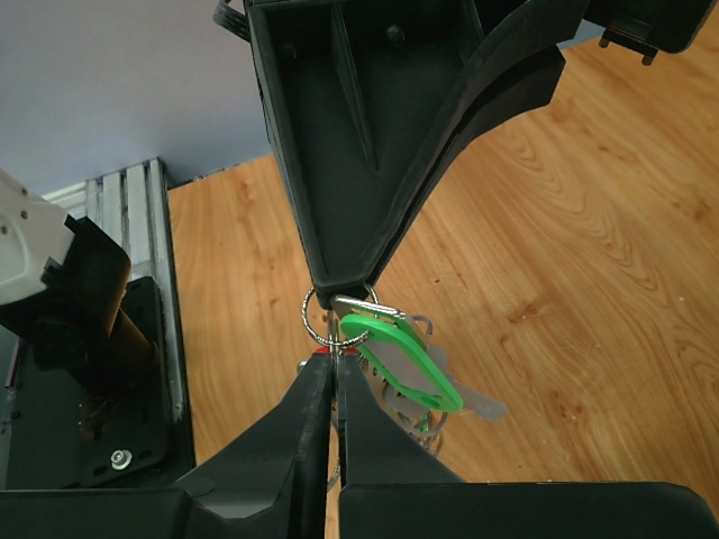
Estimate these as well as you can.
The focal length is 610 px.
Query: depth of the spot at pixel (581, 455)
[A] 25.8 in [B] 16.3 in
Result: [B]
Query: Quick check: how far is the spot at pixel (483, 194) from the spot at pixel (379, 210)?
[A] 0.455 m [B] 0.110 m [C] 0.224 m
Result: [A]
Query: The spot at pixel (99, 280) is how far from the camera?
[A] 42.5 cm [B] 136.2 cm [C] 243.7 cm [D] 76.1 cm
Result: [A]
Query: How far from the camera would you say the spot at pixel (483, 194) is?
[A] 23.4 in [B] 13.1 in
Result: [A]
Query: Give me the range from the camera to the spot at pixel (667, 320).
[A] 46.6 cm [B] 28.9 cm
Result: [A]
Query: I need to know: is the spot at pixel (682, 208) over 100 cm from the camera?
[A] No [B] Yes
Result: [A]
